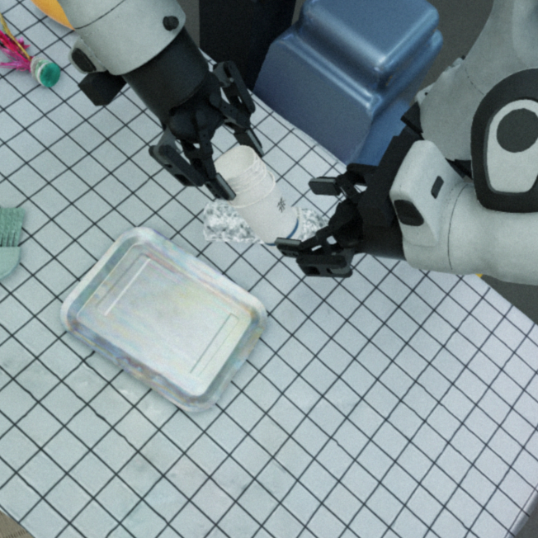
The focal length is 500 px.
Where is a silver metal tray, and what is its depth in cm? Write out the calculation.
Location: (139, 311)
Edge pixels: (92, 268), (239, 367)
Size in pixels = sqrt((239 - 92)^2 + (367 - 268)^2) = 177 px
True size ≈ 25.4 cm
Distance from the camera = focal length * true size / size in pixels = 500 * 25.4 / 177 = 71.8 cm
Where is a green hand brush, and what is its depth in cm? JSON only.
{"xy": [6, 258], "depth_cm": 70.1}
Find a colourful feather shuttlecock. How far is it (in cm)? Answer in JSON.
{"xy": [43, 69], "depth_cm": 76.6}
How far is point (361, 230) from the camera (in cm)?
52.9
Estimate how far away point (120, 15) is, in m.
0.407
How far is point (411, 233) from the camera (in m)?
0.466
